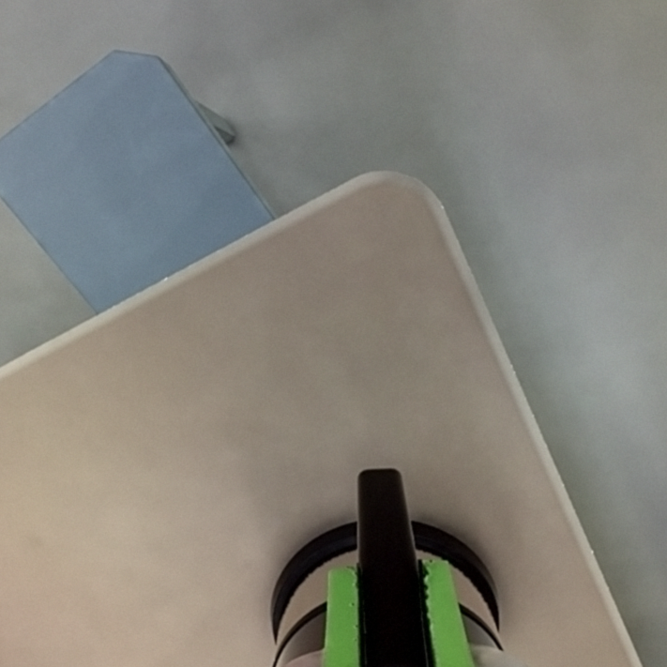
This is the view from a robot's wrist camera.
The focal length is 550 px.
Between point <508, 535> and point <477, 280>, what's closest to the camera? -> Point <508, 535>.
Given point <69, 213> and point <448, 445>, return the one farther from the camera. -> Point <69, 213>.
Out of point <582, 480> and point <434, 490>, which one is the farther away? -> Point <582, 480>.
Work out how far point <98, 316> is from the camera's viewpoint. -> Approximately 22.4 cm.
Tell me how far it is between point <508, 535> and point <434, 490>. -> Approximately 4.0 cm.
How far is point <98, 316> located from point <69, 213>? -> Approximately 52.6 cm.
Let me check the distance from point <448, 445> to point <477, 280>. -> Approximately 92.3 cm.
